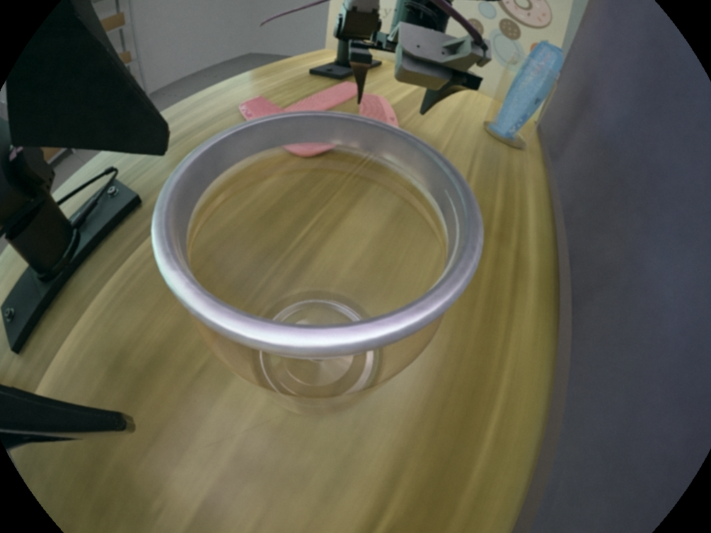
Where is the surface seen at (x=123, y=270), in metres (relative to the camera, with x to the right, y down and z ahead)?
(-0.196, 0.004, 0.173)

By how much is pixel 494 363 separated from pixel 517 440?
0.06 m

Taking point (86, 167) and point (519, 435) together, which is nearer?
point (519, 435)

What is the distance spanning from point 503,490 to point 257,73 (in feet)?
2.33

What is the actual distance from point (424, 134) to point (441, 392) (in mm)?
327

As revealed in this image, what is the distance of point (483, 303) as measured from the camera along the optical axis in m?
0.20

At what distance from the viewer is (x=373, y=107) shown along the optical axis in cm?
37.2

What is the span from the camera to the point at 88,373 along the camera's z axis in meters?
0.12

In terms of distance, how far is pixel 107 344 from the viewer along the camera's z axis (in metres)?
0.14

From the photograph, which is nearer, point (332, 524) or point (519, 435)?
point (332, 524)

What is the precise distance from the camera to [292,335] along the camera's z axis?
1.45 inches

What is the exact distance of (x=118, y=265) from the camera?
0.17 metres

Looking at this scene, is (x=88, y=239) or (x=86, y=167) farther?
(x=86, y=167)

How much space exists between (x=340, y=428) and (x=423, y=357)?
0.230 feet

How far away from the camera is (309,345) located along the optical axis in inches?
1.43

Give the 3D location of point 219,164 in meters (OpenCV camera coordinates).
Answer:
(-0.039, -0.029, 0.068)

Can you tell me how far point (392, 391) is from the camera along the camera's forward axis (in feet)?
0.51
